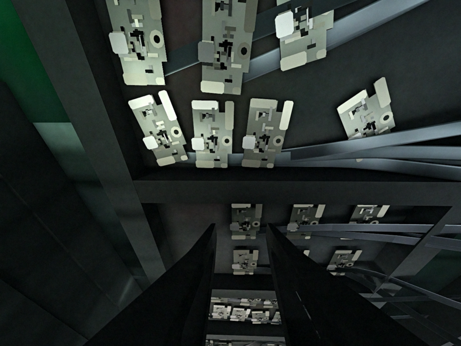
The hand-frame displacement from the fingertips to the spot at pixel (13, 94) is 14.1 centimeters left, 8.5 centimeters up and 2.2 centimeters forward.
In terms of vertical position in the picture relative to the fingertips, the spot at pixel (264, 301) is further down.
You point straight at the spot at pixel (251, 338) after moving 1.9 centimeters right and 19.8 centimeters down.
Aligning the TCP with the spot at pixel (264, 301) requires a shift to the right.
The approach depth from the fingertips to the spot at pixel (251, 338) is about 0.7 centimeters.
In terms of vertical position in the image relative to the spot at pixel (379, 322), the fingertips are further up.
